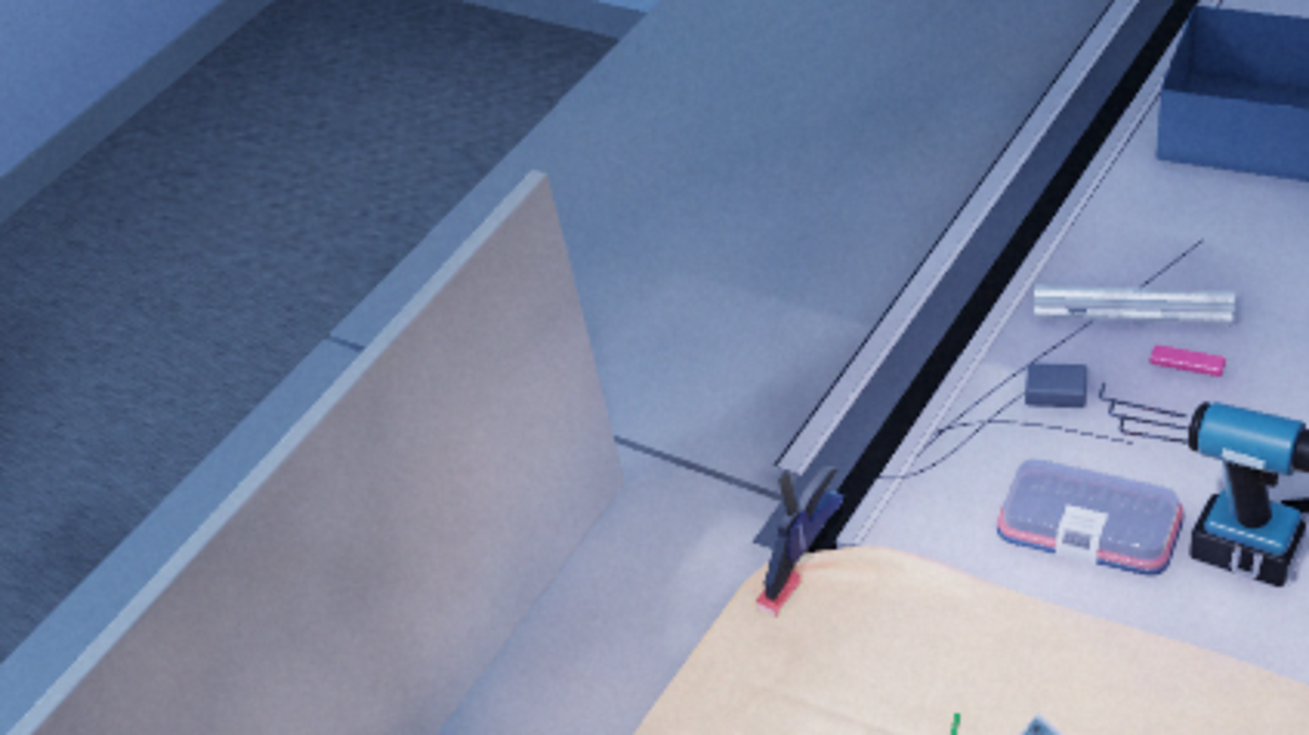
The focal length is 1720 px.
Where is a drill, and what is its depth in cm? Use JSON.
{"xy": [1224, 541], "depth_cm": 178.2}
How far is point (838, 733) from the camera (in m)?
1.73
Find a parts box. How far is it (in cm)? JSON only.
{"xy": [1264, 63], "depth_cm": 234.0}
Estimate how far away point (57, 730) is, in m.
1.29
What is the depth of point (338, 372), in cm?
218.5
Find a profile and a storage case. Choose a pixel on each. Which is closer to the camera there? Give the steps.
Profile: pixel (1122, 304), depth ≈ 205.9 cm
Storage case: pixel (1100, 529), depth ≈ 182.0 cm
Compare the depths: 182.0 < 205.9
Answer: storage case
